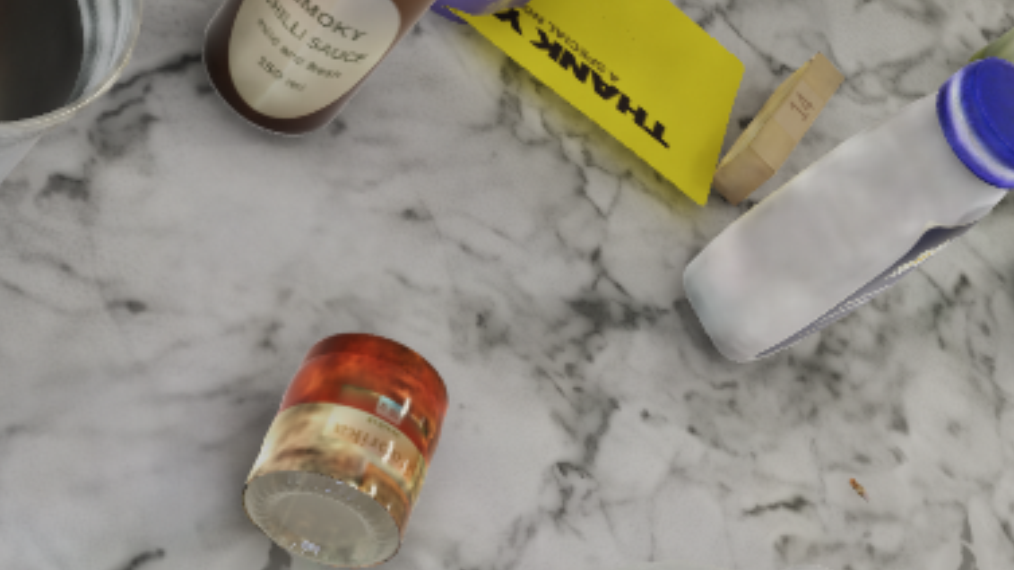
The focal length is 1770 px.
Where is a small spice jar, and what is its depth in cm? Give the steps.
Pixel: (324, 501)
Opposite edges: (304, 555), (398, 341)
Size in pixels = √((398 - 304)² + (555 - 341)²) = 234 px
Physical size ≈ 6.5 cm
Distance = focal length × physical size / size in pixels = 1770 × 6.5 / 234 = 49.2 cm
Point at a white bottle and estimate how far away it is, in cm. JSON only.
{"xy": [821, 237], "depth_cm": 56.5}
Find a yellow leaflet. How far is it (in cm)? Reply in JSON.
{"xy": [649, 60], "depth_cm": 67.2}
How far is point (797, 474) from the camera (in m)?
0.626
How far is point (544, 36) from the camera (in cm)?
64.2
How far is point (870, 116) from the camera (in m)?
0.741
